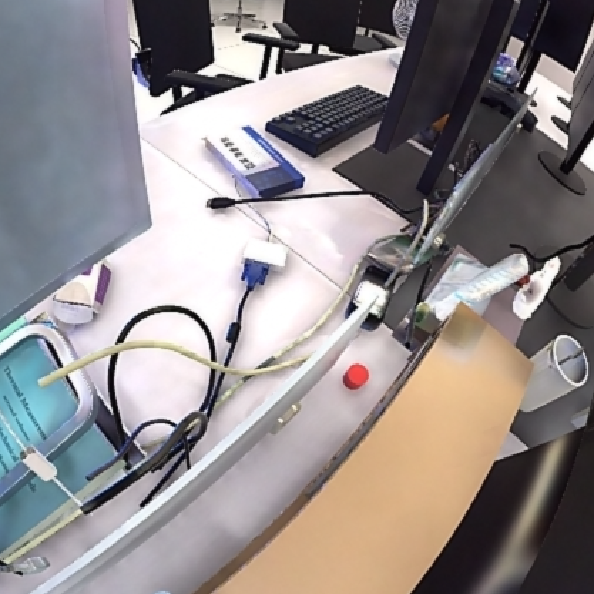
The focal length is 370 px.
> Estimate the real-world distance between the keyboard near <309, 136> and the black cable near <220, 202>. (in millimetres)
I'd say 244 millimetres.
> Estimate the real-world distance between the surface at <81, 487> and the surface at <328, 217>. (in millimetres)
I'd say 499 millimetres.
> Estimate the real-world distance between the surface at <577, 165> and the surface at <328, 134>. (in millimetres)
I'd say 1020 millimetres.
